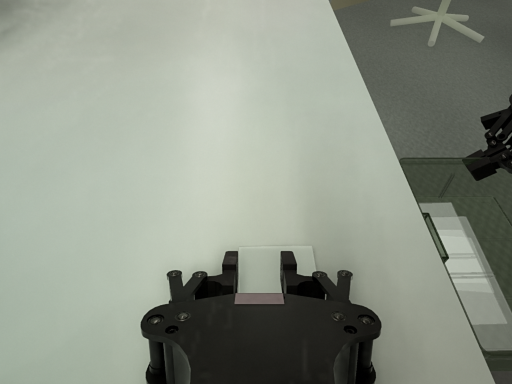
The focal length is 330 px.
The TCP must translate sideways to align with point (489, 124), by 8.4 in to the right.
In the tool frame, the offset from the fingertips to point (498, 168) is 8.2 in to the right, 1.6 in up and 4.1 in forward.
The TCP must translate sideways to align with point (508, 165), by 8.0 in to the right.
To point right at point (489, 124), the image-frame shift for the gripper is up.
